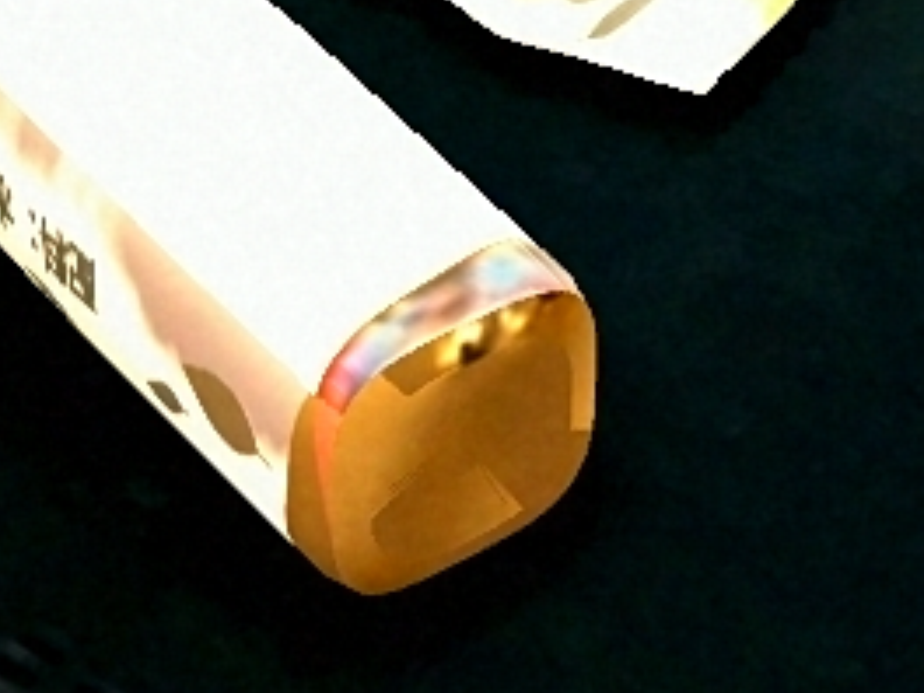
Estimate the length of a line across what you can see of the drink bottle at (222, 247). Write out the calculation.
True size: about 6.9 cm
Endpoints: (110, 360), (374, 96)
Apparent size = sqrt((374 - 110)^2 + (360 - 96)^2) = 373 px
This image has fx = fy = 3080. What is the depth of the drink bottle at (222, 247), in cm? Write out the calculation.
Distance from the camera = focal length * true size / apparent size = 3080 * 6.9 / 373 = 57.0 cm
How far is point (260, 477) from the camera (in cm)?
53.7
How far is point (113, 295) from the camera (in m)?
0.553
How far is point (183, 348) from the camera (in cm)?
53.9
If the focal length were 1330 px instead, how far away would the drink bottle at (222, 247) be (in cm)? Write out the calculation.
Distance from the camera = focal length * true size / apparent size = 1330 * 6.9 / 373 = 24.6 cm
